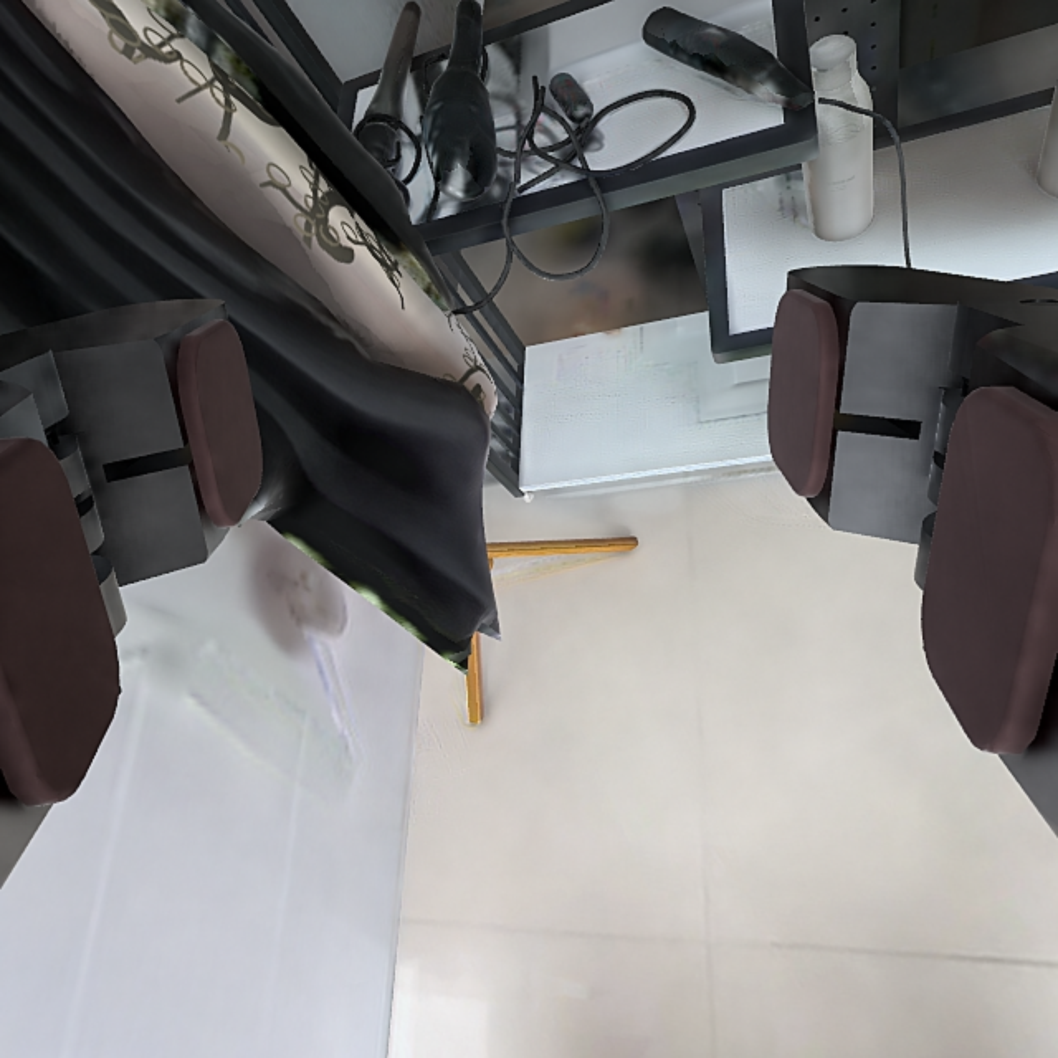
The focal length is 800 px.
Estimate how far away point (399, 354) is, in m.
0.71
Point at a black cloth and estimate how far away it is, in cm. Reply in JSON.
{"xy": [280, 98], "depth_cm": 57.0}
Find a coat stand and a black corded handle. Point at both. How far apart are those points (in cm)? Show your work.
Coat stand: at (600, 544), depth ≈ 136.6 cm
Black corded handle: at (708, 50), depth ≈ 76.8 cm
Offset across the image ≈ 49.0 cm
Depth offset = 136.6 - 76.8 = 59.8 cm
Total distance = √(offset across the image² + depth offset²) = √(49.0² + 59.8²) = 77.3 cm
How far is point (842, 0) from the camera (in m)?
0.89
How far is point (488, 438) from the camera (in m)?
0.74
